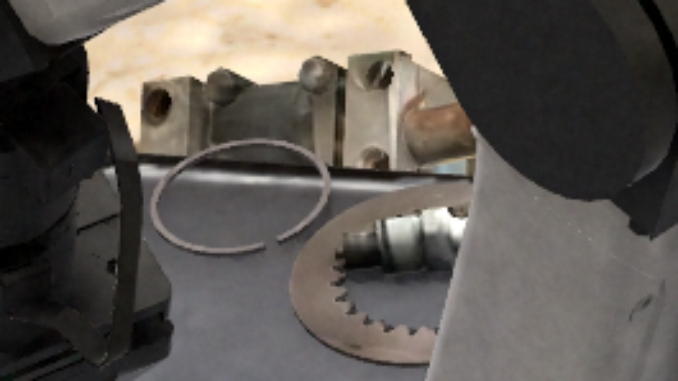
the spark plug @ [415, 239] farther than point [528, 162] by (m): 0.5
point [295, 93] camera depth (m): 1.7
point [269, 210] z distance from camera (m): 1.6
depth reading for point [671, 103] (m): 1.0
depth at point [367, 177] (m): 1.6
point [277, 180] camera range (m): 1.6
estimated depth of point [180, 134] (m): 1.7
